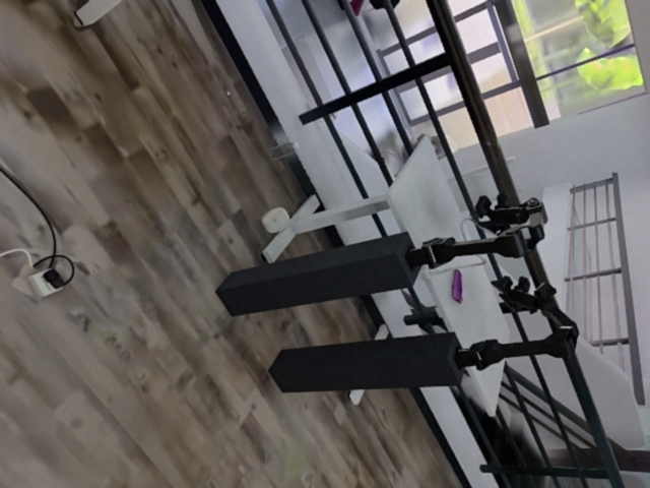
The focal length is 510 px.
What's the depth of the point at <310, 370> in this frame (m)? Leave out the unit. 2.20
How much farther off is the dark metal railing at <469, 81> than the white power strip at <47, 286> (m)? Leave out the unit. 0.72
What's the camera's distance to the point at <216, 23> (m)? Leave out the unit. 2.50
